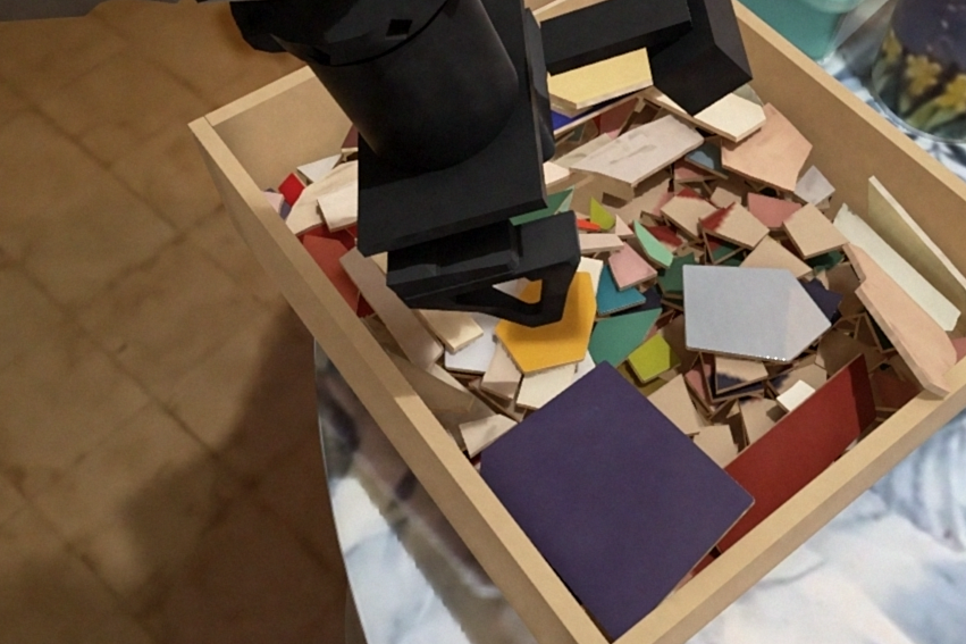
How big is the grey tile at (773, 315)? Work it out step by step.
Physical size ≈ 6.8 cm
Edges: (684, 312), (826, 317)
Size in pixels = √((826 − 684)² + (317 − 312)²) = 142 px
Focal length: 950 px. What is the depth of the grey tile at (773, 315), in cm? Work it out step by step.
Distance = focal length × physical size ÷ size in pixels = 950 × 6.8 ÷ 142 = 45.5 cm
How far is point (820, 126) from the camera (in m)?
0.515
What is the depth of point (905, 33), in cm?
56.2
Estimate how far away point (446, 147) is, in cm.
30.9
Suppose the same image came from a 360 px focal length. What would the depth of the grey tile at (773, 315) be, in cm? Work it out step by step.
Distance = focal length × physical size ÷ size in pixels = 360 × 6.8 ÷ 142 = 17.2 cm
